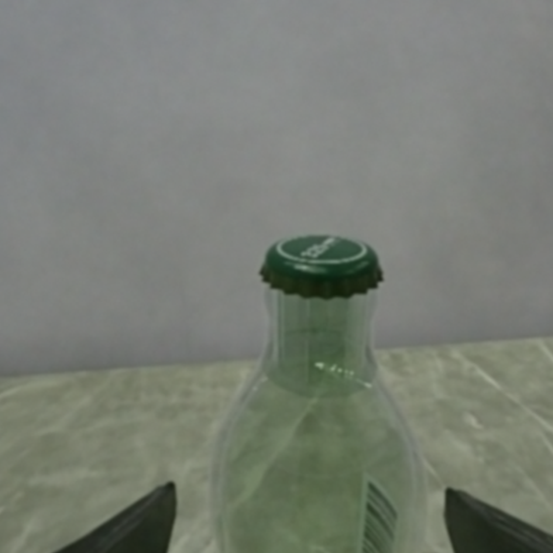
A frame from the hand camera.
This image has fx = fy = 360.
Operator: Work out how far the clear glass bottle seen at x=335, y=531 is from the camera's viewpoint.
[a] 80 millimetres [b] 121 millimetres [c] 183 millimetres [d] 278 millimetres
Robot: [a]
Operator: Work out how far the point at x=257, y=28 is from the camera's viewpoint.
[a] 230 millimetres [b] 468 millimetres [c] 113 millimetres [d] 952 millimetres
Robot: [a]
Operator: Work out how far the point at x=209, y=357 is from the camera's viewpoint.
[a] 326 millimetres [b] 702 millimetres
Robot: [a]
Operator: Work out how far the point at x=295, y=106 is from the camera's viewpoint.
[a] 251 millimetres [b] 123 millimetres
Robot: [a]
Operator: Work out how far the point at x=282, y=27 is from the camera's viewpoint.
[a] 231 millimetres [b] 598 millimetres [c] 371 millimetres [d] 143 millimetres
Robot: [a]
